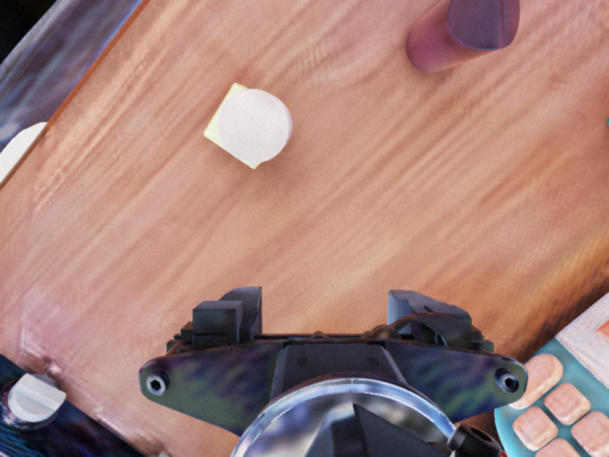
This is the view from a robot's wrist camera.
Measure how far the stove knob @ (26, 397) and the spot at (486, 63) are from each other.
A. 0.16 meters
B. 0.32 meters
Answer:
B.
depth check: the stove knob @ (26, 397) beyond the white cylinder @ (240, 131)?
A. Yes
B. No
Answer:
A.
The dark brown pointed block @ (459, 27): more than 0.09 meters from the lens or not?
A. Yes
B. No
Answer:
A.
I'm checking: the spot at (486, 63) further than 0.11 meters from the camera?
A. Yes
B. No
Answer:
A.
